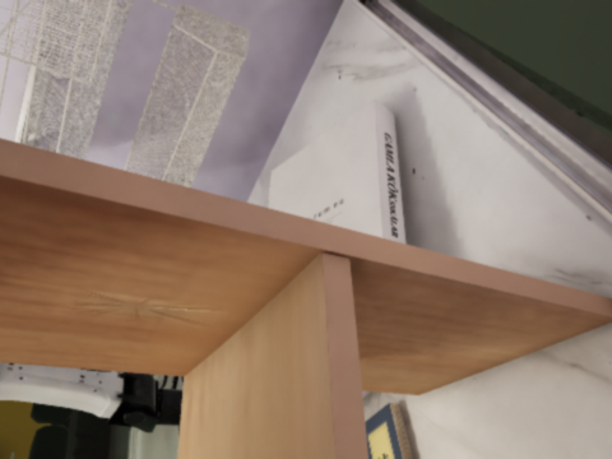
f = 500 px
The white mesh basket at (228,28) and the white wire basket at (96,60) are 15.6 inches apart.
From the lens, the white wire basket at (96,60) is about 17.7 inches away.
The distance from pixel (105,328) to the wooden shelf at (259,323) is 3.2 inches.
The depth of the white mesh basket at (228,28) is 31.6 inches.
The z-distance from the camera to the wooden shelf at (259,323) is 10.2 inches.
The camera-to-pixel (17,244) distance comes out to 7.7 inches.
